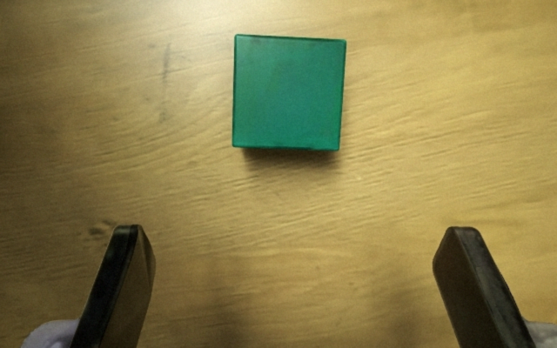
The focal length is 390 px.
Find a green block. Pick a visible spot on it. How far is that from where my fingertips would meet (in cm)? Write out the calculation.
Where the fingertips would meet: at (295, 209), depth ≈ 12.4 cm
Green block: at (285, 105), depth ≈ 17.6 cm
Forward = object depth - fingertip depth = 17.6 - 12.4 = 5.2 cm
Right of the fingertips ≈ -0.2 cm
Down from the fingertips ≈ -4.2 cm
Total distance = √(forward² + right² + down²) = √(5.2² + (-0.2)² + (-4.2)²) = 6.7 cm
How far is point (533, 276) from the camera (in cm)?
25.4
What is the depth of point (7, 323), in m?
0.240
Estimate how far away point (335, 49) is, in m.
0.173
